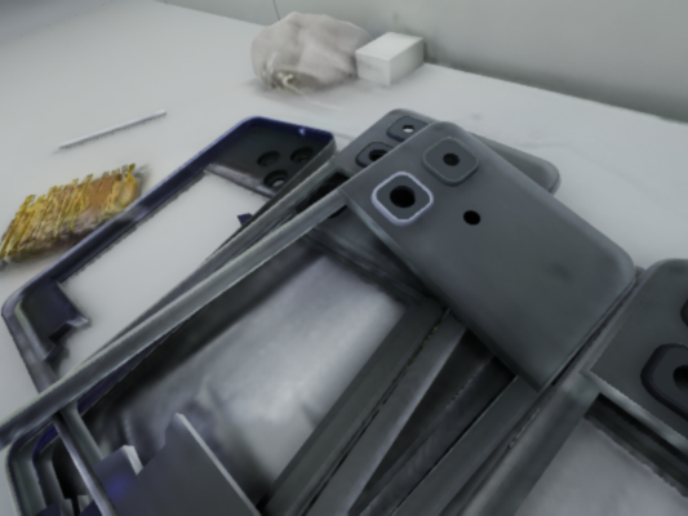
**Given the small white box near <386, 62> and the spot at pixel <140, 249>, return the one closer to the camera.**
the spot at pixel <140, 249>

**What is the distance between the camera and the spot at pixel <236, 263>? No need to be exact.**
around 4 inches

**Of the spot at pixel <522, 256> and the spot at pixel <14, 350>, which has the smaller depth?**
the spot at pixel <522, 256>

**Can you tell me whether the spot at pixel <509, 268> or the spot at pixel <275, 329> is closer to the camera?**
the spot at pixel <509, 268>

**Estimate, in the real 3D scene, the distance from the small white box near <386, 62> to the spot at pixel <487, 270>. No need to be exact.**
around 7 inches

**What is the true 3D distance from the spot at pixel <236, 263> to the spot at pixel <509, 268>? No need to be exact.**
around 3 inches

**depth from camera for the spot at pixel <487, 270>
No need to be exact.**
around 3 inches

